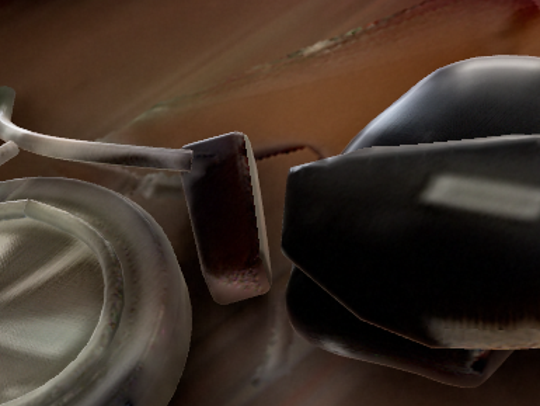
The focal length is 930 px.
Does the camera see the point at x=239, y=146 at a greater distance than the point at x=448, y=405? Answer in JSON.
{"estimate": true}

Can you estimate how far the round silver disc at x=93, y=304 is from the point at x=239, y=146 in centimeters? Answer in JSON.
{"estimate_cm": 4.5}

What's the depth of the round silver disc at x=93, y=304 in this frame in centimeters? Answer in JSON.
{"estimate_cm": 16.8}

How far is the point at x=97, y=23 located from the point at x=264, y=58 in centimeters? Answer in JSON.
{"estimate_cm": 4.9}

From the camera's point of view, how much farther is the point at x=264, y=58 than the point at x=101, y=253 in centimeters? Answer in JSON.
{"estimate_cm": 5.6}

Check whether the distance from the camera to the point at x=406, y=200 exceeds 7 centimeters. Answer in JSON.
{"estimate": true}

